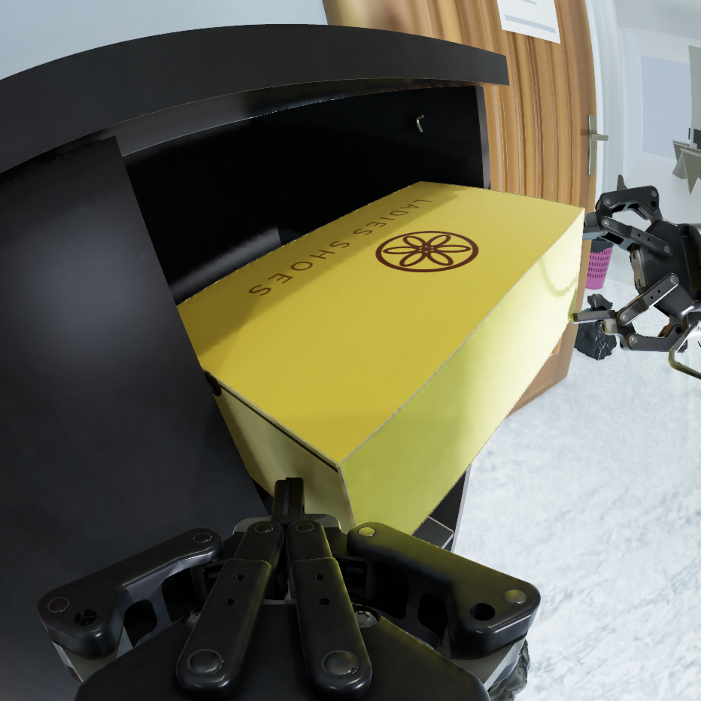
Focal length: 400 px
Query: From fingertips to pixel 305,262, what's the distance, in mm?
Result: 144 millimetres.
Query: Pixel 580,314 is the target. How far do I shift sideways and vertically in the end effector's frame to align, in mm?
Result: Right: 225 millimetres; up: 85 millimetres.
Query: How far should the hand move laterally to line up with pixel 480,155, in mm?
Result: Right: 160 millimetres.
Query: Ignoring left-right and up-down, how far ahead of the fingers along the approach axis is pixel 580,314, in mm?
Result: 118 millimetres.
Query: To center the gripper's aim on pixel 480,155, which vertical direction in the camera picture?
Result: Up.
